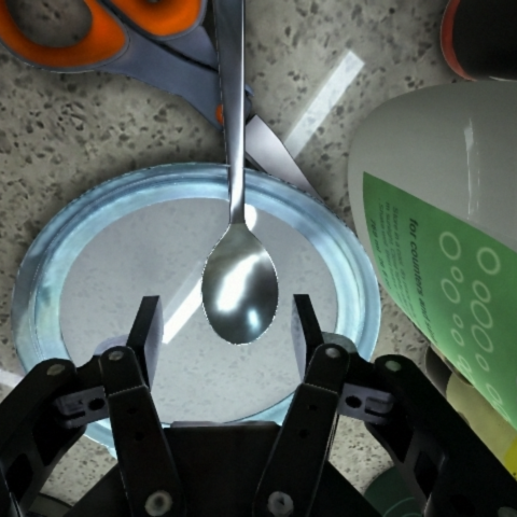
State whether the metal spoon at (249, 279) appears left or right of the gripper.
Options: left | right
right
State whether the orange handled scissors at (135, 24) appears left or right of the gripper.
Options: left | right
left
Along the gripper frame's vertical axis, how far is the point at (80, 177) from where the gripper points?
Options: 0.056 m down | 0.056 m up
0.056 m up
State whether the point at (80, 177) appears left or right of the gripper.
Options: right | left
left
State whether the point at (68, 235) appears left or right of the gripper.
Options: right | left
left
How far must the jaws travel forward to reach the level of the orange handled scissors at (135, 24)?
0.011 m
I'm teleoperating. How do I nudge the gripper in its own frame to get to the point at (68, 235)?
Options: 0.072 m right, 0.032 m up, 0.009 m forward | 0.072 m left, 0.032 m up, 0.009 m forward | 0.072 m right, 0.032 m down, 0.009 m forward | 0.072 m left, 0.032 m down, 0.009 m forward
0.072 m left, 0.032 m up, 0.009 m forward
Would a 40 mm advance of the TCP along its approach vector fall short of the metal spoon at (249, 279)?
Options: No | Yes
No
